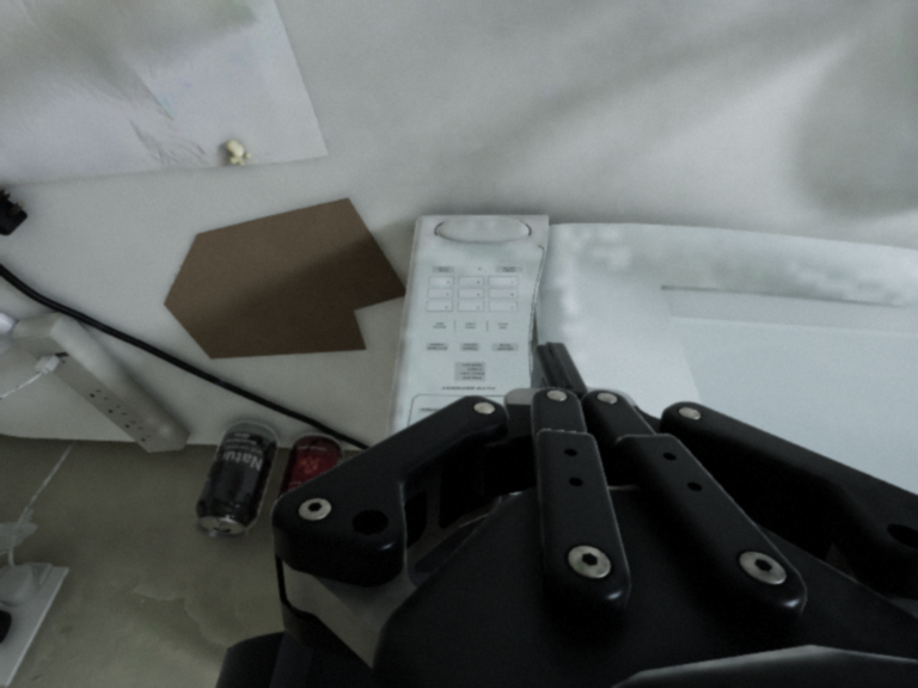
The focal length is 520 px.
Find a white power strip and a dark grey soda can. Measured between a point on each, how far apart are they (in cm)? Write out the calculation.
White power strip: pixel (59, 352), depth ≈ 49.4 cm
Dark grey soda can: pixel (238, 501), depth ≈ 55.2 cm
Gap in the image plane ≈ 21.5 cm
Depth gap = 55.2 - 49.4 = 5.8 cm
Total distance = √(gap in the image plane² + depth gap²) = √(21.5² + 5.8²) = 22.3 cm
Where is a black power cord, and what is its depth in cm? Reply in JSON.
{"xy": [42, 300], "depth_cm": 46.8}
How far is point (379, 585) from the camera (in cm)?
8.4
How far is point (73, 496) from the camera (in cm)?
64.4
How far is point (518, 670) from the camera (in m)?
0.065
